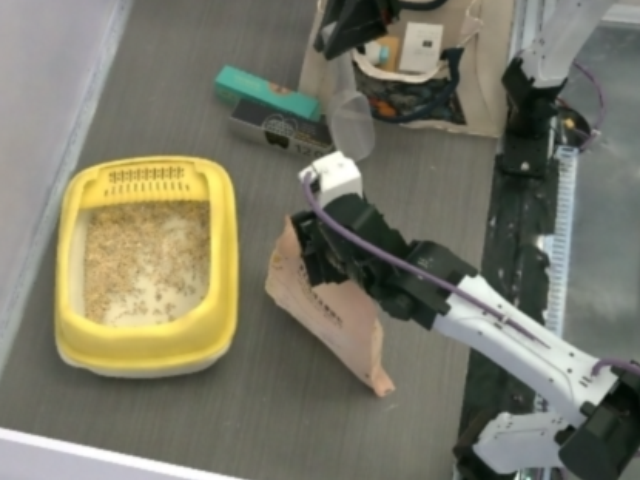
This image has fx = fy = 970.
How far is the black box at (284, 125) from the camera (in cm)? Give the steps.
Physical span ≈ 6.4 cm
Edges: (277, 148), (289, 112)
Span in the image = sqrt((289 - 277)^2 + (148 - 112)^2) = 38 px
Depth = focal length * physical span / span in the image = 970 * 6.4 / 38 = 163.4 cm
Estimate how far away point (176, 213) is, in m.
1.630
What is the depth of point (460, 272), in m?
1.014
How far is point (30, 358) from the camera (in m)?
1.544
